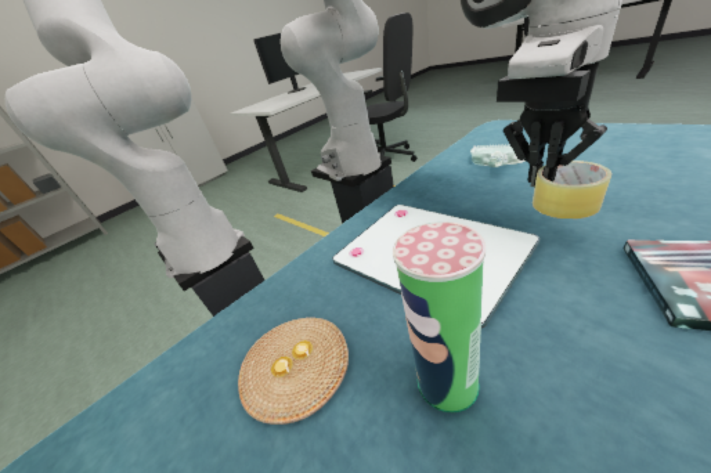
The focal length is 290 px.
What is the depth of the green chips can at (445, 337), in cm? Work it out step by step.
Actual size ≈ 6.2 cm
Opposite edges: (409, 339), (479, 336)
Size in the image = √((479 − 409)² + (339 − 336)²) = 70 px
Depth = focal length × actual size ÷ size in the image = 290 × 6.2 ÷ 70 = 25.7 cm
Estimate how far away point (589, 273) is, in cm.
42.3
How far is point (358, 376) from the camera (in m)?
0.374
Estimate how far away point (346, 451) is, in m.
0.311
